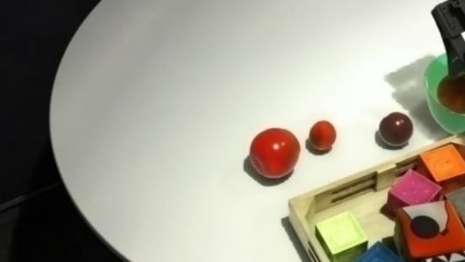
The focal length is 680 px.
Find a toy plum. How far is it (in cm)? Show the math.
Pixel: (394, 130)
Edge pixels: (384, 141), (408, 117)
Apparent span = sqrt((408 - 384)^2 + (141 - 117)^2) = 34 px
Real span: about 5.2 cm
Distance = focal length * real span / apparent span = 680 * 5.2 / 34 = 104.0 cm
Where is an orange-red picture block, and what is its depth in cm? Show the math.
Pixel: (420, 239)
Edge pixels: (397, 250), (460, 219)
Apparent span = sqrt((460 - 397)^2 + (250 - 219)^2) = 70 px
Real span: about 9.5 cm
Distance = focal length * real span / apparent span = 680 * 9.5 / 70 = 92.3 cm
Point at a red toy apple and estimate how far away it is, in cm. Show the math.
Pixel: (269, 145)
Edge pixels: (256, 170), (292, 134)
Apparent span = sqrt((292 - 256)^2 + (170 - 134)^2) = 51 px
Real span: about 7.8 cm
Distance = focal length * real span / apparent span = 680 * 7.8 / 51 = 104.0 cm
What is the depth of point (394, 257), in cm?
87.9
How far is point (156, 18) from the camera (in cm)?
133.9
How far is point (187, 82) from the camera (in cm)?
121.3
